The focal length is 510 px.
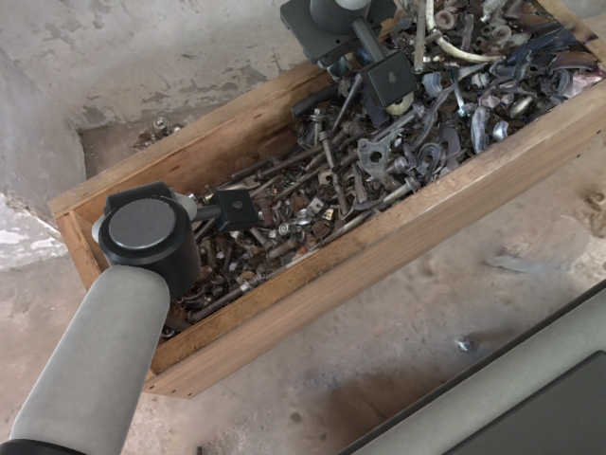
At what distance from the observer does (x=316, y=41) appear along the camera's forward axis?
50.1 centimetres

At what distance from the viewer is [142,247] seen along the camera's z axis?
1.134 ft

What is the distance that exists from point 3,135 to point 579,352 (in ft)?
2.16

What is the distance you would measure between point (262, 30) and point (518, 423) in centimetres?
57.1

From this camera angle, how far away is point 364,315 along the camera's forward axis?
701 mm

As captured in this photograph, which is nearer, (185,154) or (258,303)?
(258,303)

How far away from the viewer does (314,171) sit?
0.65 meters

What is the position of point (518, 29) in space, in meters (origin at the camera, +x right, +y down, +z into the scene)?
(0.258, -0.237, 0.617)

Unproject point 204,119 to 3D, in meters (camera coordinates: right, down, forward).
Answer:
(-0.116, -0.126, 0.603)

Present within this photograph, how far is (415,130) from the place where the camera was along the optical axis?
60.2cm

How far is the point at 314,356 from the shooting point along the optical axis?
0.69 m

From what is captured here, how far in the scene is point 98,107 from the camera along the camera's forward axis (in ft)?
2.61

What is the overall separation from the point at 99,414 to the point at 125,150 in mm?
613

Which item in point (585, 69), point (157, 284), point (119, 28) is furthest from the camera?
point (119, 28)

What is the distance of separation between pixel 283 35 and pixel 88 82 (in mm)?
289

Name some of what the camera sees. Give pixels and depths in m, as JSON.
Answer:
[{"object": "long socket head bolt", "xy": [351, 98], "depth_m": 0.622}, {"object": "flanged bolt", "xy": [322, 136], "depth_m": 0.631}]

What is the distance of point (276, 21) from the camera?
703mm

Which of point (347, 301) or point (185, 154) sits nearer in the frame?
point (185, 154)
